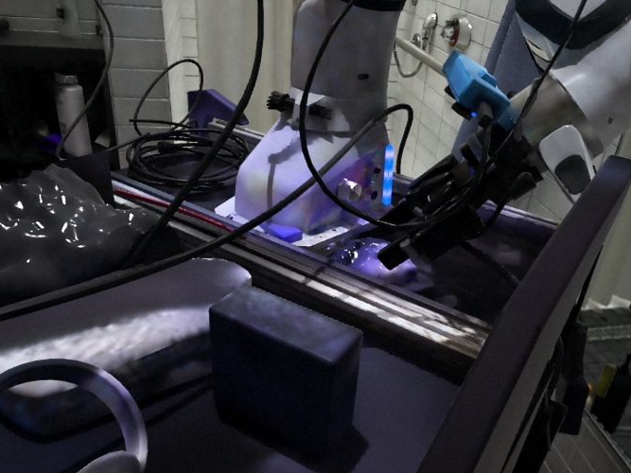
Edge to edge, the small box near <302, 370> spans eleven centimetres.
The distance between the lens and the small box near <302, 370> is thirty-four centimetres.
